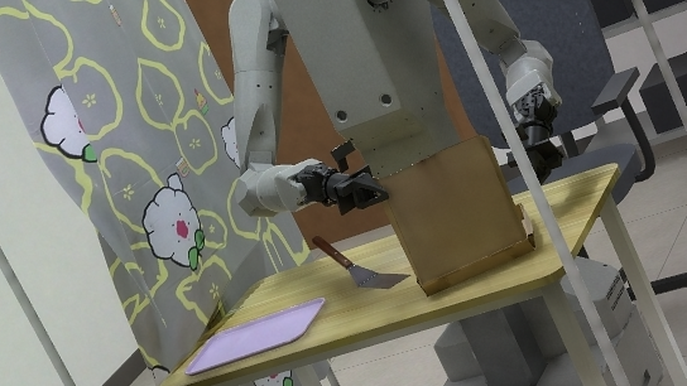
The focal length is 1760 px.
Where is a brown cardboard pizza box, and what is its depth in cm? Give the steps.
Location: (438, 221)
Opposite edges: (431, 155), (482, 272)
Size in pixels = sqrt((482 - 431)**2 + (272 - 155)**2) = 128 px
Real size ~ 26.0 cm
Distance from the camera = focal length * real size / size in pixels = 1760 * 26.0 / 128 = 357.5 cm
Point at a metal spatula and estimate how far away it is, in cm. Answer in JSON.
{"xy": [365, 280], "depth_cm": 389.8}
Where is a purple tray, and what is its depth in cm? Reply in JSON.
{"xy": [291, 323], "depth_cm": 386.1}
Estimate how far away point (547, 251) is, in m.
3.514
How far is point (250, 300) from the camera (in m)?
4.194
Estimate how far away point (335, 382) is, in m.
4.695
